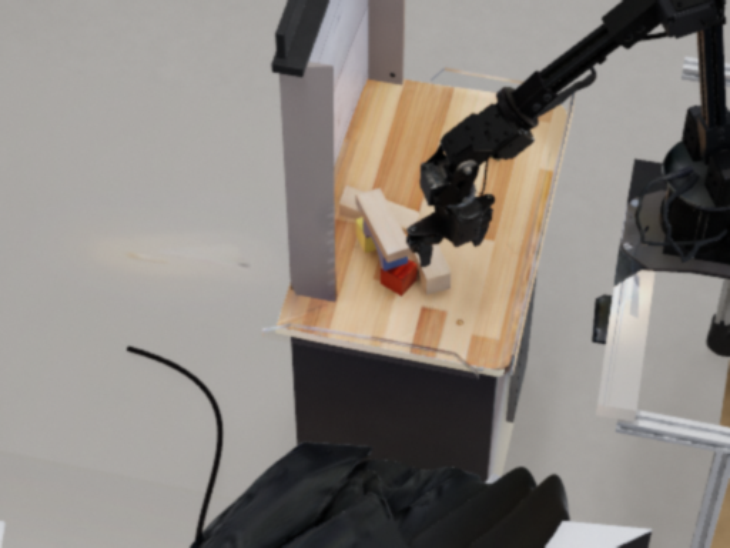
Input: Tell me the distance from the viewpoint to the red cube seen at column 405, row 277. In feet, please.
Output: 6.8 feet
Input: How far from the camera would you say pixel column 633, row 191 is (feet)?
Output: 7.0 feet
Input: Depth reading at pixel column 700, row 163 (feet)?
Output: 6.6 feet
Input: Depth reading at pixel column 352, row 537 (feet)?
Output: 6.2 feet
